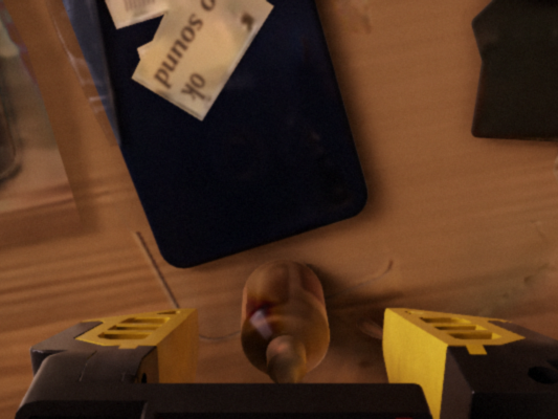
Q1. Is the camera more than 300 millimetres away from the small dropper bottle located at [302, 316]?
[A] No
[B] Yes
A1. A

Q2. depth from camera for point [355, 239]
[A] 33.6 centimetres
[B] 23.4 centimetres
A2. B

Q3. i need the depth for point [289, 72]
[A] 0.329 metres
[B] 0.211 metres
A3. B

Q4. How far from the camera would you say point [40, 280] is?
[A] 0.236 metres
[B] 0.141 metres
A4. A

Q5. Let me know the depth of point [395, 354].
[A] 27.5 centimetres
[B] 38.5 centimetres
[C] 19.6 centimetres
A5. C

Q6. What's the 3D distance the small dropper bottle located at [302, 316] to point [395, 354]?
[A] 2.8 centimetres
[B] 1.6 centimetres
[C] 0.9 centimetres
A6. A

